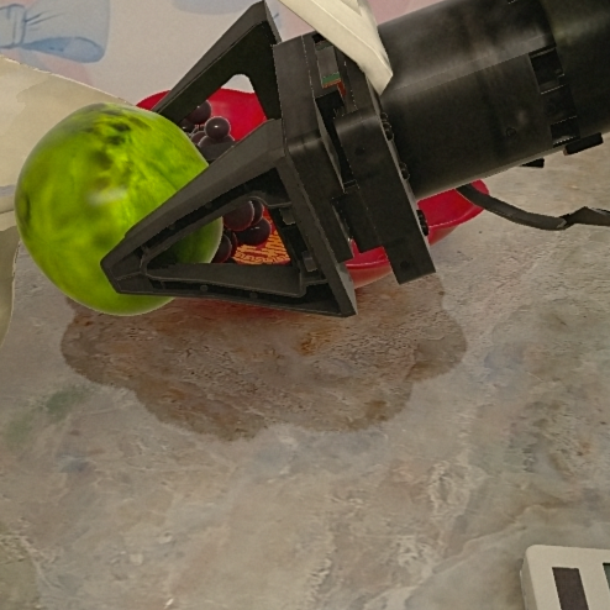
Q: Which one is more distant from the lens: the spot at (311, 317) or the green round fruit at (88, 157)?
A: The spot at (311, 317).
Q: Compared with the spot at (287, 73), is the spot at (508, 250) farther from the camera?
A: Yes.
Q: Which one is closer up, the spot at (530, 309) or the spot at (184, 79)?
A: The spot at (184, 79).
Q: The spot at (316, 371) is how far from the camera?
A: About 61.5 cm.
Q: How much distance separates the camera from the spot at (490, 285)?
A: About 69.9 cm.
